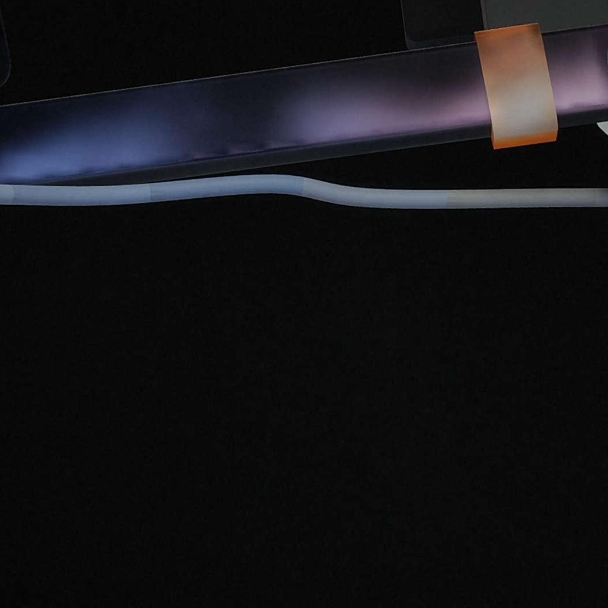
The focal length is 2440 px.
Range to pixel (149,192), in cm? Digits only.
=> 54.9
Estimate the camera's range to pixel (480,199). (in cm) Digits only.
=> 56.4
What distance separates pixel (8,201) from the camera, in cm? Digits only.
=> 53.1
